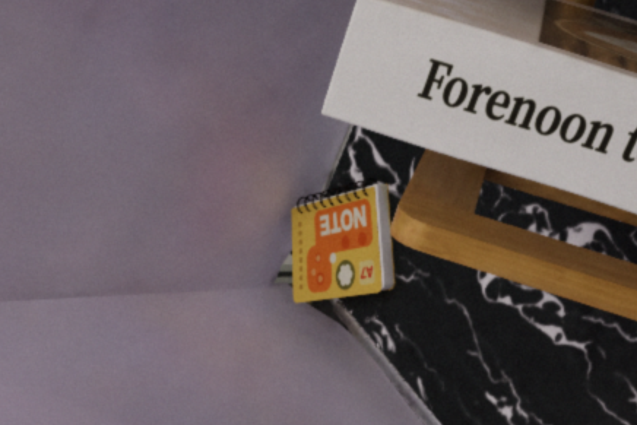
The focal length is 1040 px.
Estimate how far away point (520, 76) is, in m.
0.341
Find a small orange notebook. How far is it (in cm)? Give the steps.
Pixel: (342, 231)
Endpoints: (337, 188), (345, 296)
Size in pixels = √((345 - 337)² + (296 - 188)²) = 108 px
Actual size ≈ 8.4 cm
Distance from the camera = focal length × actual size / size in pixels = 1040 × 8.4 / 108 = 80.9 cm
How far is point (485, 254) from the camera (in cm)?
39.1
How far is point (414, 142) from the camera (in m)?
0.359
